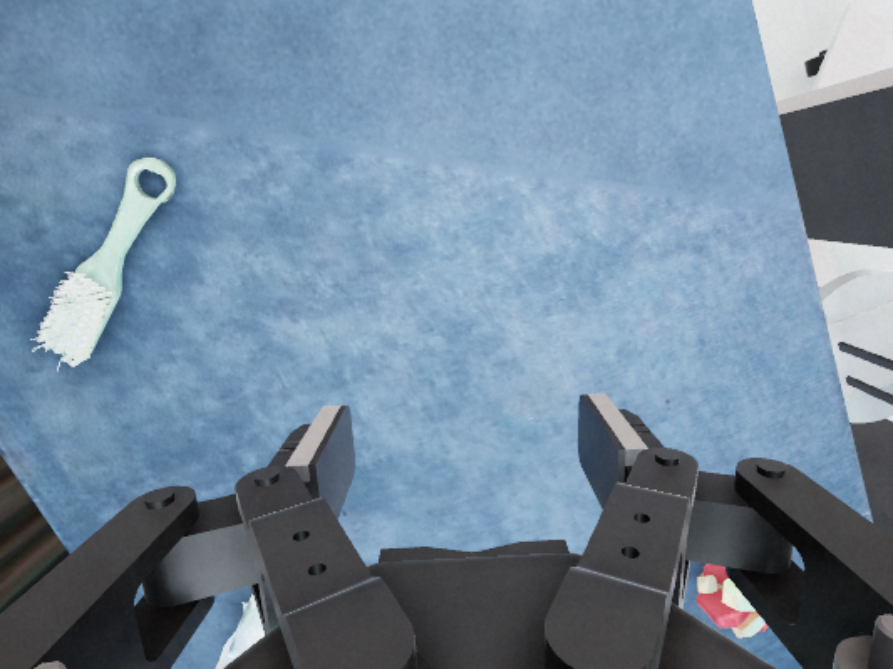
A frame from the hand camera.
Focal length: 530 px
**Where is point 758,223 relative to my fingertips, in my own frame (centimeters)?**
It needs 22 cm to the right, 4 cm up and 25 cm forward.

**Could you tell me how far to the left or right point 759,114 is from the fingers (centimeters)?**
My estimate is 21 cm to the right.

**Determine the left-right offset of the green brush at 64,322 from the fingertips. Give it in centimeters.**
Probably 28 cm to the left.

**How far left/right must the TCP travel to sit in line with point 726,317 (centimeters)?**
Maybe 20 cm to the right.

**The green brush at 64,322: still ahead of the fingertips after they advance 44 cm in the direction they face?**
No.

**Tell me how much farther the gripper must advance to line up with point 726,317. Give it in centimeters.**
Approximately 25 cm.

**Quick one: depth of point 759,114 (centimeters)?**
The depth is 37 cm.

